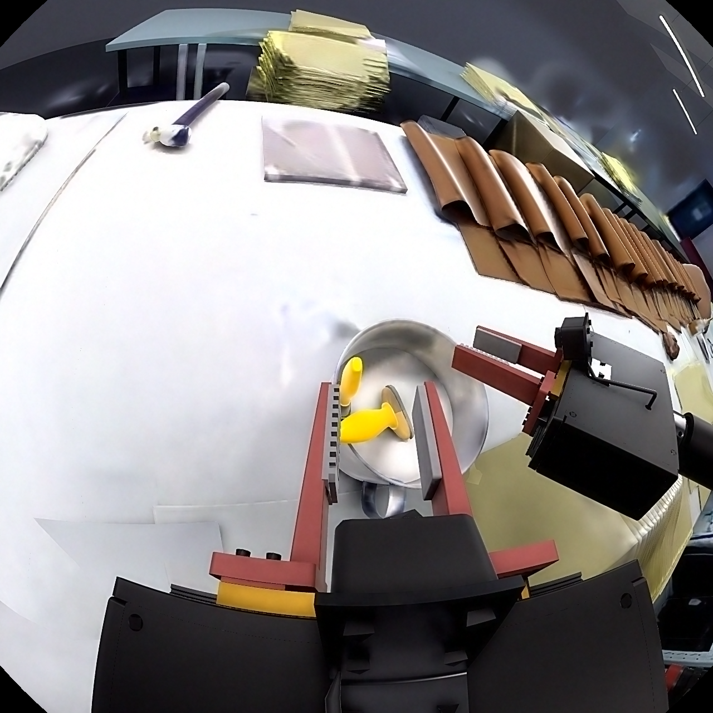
Estimate the camera's range to the square plate at pixel (304, 147). Report lengths in m.
~0.46 metres.
How far away does the pale yellow sheet at pixel (699, 375) sit from the point where this was shot (m)?
~0.88 metres.
please estimate depth for the yellow handled brush at pixel (400, 424)
Report lengths in m.
~0.27 metres.
